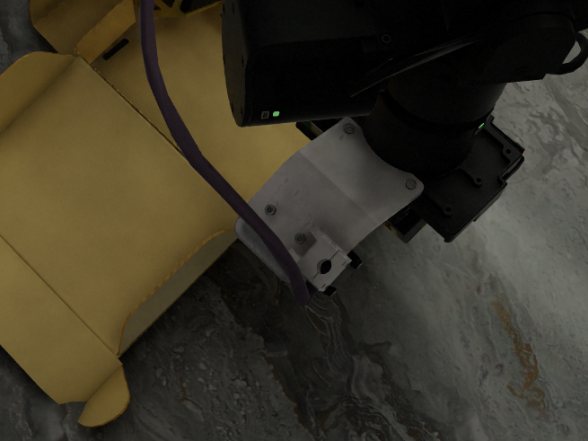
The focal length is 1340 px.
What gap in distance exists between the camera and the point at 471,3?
0.485 meters

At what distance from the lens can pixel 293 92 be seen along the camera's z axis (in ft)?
1.787

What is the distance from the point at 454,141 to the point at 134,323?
0.652ft

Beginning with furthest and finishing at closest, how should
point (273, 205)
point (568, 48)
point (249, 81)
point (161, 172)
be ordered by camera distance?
point (161, 172) → point (273, 205) → point (249, 81) → point (568, 48)

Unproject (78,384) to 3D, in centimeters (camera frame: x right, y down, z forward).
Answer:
(-11.5, 8.8, 71.5)

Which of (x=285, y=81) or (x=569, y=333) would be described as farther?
(x=569, y=333)

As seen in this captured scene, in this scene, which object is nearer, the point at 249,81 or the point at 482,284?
the point at 249,81

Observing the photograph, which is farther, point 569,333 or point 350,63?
point 569,333

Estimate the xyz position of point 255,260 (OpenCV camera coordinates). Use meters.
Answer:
(-0.022, 0.022, 0.760)

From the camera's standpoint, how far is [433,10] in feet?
1.753

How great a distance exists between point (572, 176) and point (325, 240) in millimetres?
256

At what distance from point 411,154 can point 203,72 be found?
0.696 feet

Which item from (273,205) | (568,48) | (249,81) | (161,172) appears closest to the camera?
(568,48)

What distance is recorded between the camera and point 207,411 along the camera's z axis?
0.724m

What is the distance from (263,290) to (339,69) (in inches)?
9.27

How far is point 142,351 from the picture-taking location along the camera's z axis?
73.1 centimetres

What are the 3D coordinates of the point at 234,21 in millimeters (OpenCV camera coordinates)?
(-24, -82, 547)

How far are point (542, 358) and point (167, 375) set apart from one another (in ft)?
0.694

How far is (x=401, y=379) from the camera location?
74.5 cm

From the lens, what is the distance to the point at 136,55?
0.793 m

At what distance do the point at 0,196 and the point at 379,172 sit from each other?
0.226 metres

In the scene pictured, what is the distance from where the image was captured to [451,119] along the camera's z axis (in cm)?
58.7

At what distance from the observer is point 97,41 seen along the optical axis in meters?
0.765
